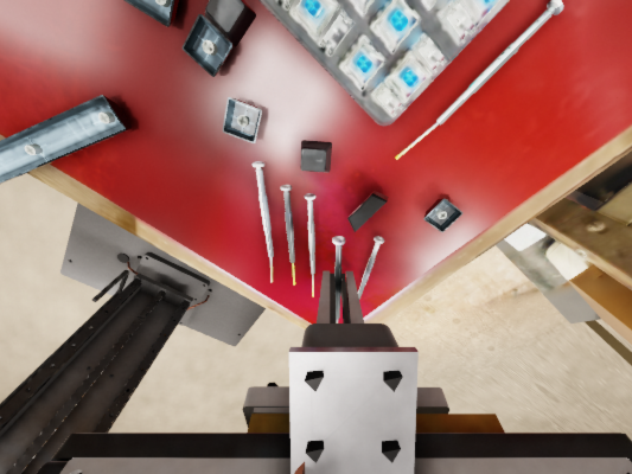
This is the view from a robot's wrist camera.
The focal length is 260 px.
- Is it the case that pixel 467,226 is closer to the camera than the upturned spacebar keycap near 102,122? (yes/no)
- No
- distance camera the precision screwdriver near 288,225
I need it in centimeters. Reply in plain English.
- In this image, the depth of the precision screwdriver near 288,225 is roughly 17.6 centimeters.
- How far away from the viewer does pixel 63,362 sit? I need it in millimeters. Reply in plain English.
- Pixel 63,362 sits 474 millimeters from the camera.
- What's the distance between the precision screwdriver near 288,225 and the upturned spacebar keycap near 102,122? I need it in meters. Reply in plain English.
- The direct distance between the precision screwdriver near 288,225 and the upturned spacebar keycap near 102,122 works out to 0.116 meters.
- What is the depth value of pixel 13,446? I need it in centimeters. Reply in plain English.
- The distance between the lens and pixel 13,446 is 40.1 centimeters.
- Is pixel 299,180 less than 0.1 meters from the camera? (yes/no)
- No
